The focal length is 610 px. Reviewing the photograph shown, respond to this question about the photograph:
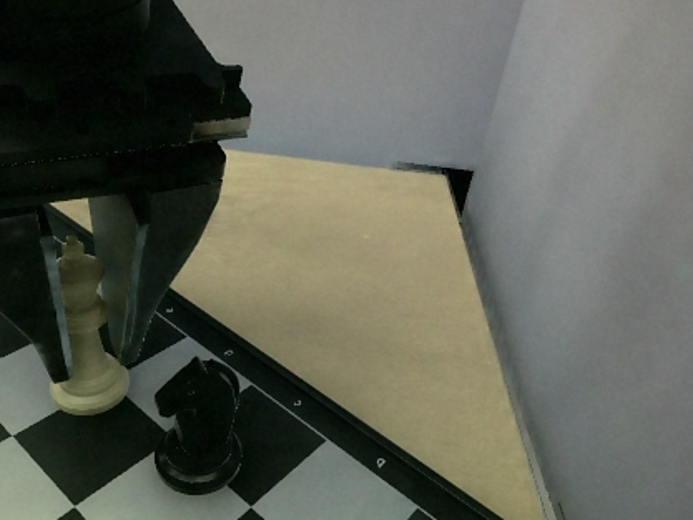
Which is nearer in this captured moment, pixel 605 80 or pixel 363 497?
pixel 363 497

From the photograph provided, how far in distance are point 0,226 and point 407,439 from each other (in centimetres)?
16.5

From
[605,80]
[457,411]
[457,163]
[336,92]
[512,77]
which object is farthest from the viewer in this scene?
[457,163]

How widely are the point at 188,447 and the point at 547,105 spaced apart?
28.4cm

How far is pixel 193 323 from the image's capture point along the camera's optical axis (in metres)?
0.241

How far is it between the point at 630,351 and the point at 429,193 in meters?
0.206

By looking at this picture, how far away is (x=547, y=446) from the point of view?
303mm

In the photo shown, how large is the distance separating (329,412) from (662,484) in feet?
0.374

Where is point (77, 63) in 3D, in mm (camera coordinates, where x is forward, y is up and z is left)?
(135, 45, 62)

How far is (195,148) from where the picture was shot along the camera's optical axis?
153mm

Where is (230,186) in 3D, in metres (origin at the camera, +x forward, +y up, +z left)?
(0.394, 0.048, 0.077)

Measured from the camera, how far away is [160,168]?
14.4cm

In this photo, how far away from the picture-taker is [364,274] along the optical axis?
32.9cm

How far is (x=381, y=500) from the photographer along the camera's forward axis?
0.185 m

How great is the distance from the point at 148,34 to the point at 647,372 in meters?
0.203

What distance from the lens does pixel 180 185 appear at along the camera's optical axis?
14.9 cm

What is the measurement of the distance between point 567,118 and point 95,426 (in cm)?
27.2

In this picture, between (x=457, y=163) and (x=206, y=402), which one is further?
(x=457, y=163)

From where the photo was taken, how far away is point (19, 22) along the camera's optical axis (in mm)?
123

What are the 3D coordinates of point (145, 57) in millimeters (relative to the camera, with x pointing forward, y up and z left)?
(144, 49, 49)

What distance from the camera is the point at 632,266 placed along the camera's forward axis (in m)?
0.249

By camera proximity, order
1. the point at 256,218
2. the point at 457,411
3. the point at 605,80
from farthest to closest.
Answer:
the point at 256,218 > the point at 605,80 > the point at 457,411

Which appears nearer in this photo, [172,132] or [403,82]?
[172,132]
